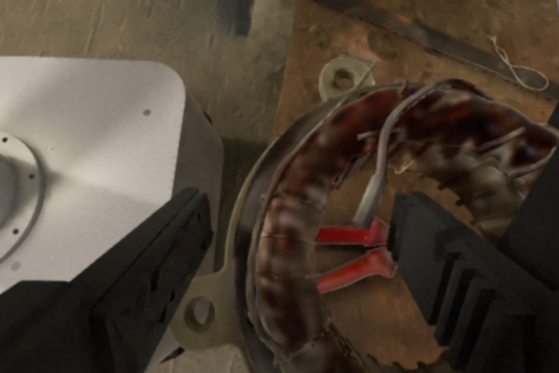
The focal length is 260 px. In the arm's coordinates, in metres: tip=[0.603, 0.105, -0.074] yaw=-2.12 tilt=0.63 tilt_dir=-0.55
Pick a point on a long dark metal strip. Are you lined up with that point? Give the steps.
Long dark metal strip: pixel (378, 16)
Going straight down, the gripper lands at: (301, 224)
Offset right in the picture ≈ 0.093 m
Offset up in the picture ≈ 0.261 m
Picture right, in the arm's axes = (cos(yaw), sin(yaw)) = (cos(-2.12), sin(-2.12)) = (-0.522, -0.853)
Picture up, in the arm's axes = (-sin(yaw), cos(yaw)) = (0.853, -0.522)
Move = offset right × picture right + offset up × picture up = 0.093 × (-0.522, -0.853) + 0.261 × (0.853, -0.522) = (0.174, -0.216) m
Target = tip + move = (0.603, 0.105) + (0.174, -0.216) = (0.777, -0.111) m
Distance to move = √(0.174² + (-0.216)²) = 0.277 m
Lined up (within 0.02 m)? 0.277 ≥ 0.02, so no
